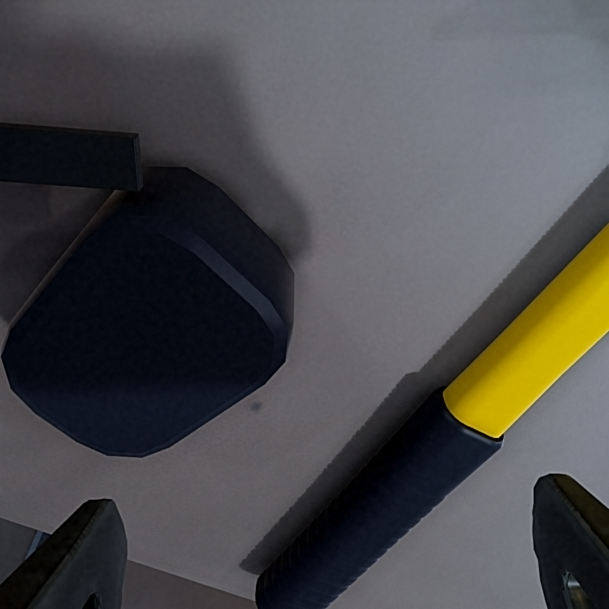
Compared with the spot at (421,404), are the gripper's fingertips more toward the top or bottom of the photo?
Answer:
Bottom.
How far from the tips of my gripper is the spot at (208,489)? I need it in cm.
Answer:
Roughly 13.7 centimeters.
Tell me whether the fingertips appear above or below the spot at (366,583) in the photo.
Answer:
Above.
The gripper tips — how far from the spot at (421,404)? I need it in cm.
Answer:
Roughly 9.9 centimeters.
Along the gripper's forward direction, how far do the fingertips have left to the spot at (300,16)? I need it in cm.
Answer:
Roughly 8.4 centimeters.
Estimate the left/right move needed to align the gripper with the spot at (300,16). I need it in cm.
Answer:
Left by 0.4 centimeters.
